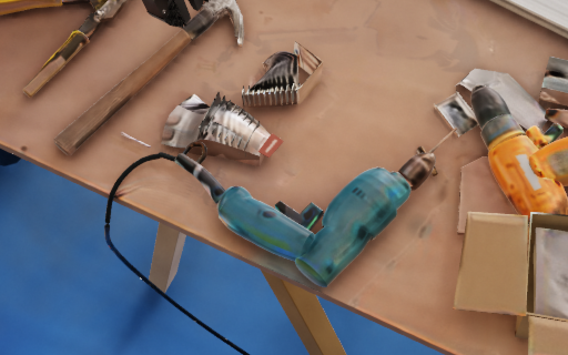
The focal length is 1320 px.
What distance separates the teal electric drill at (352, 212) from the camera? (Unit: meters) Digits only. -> 1.56
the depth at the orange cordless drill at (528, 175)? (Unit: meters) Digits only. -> 1.57
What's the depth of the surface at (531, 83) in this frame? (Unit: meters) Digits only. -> 1.69
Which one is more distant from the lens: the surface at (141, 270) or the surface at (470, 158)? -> surface at (141, 270)
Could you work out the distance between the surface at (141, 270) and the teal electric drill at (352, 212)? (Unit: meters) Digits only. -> 0.88
